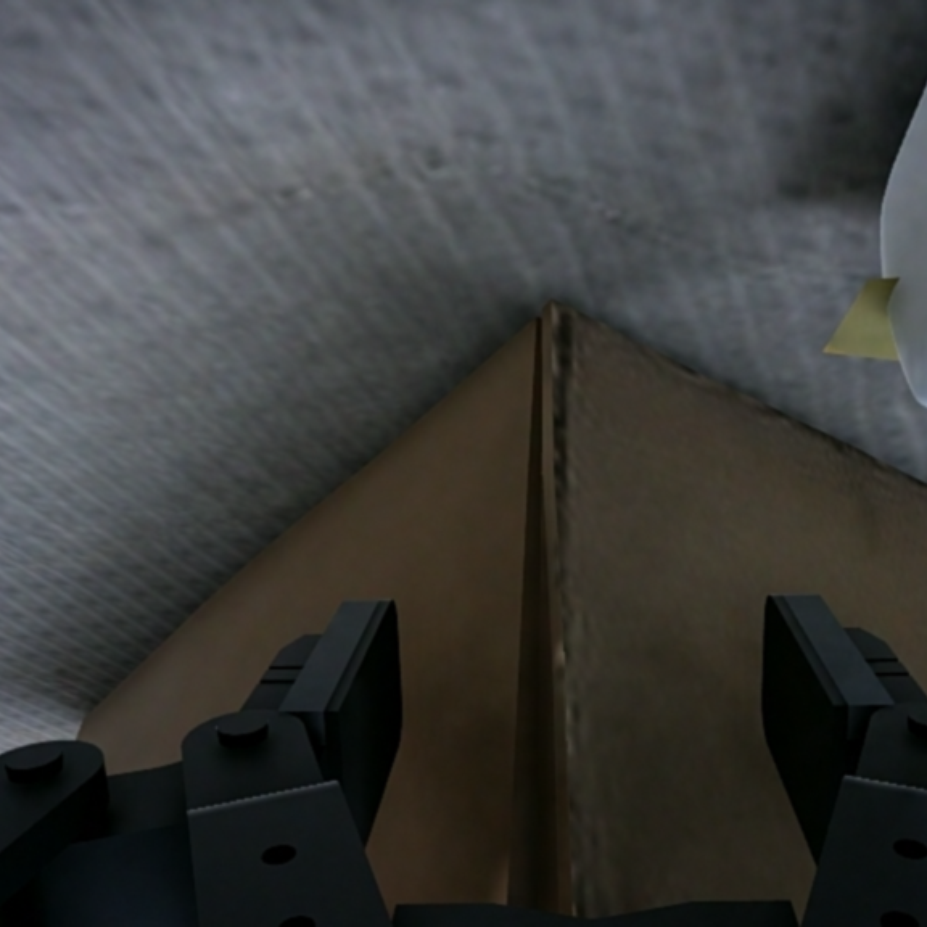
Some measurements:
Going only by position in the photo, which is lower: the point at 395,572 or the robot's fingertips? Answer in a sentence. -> In the photo, the robot's fingertips appear lower than the point at 395,572.
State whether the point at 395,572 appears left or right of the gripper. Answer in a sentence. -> Relative to the end effector, the point at 395,572 falls on the left.
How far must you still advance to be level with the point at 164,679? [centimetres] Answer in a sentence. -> Along the gripper's pointing direction, the point at 164,679 lies ahead of the fingertips by 11.8 centimetres.
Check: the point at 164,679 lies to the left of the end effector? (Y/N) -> Y.
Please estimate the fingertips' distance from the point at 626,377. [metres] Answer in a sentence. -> Measured from the fingertips, the point at 626,377 is 0.053 metres away.
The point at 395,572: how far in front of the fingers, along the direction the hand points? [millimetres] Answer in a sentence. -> To be level with the point at 395,572, the gripper must still advance 40 millimetres.
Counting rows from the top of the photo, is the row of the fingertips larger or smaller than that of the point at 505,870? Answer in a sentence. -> The row number is smaller for the fingertips.
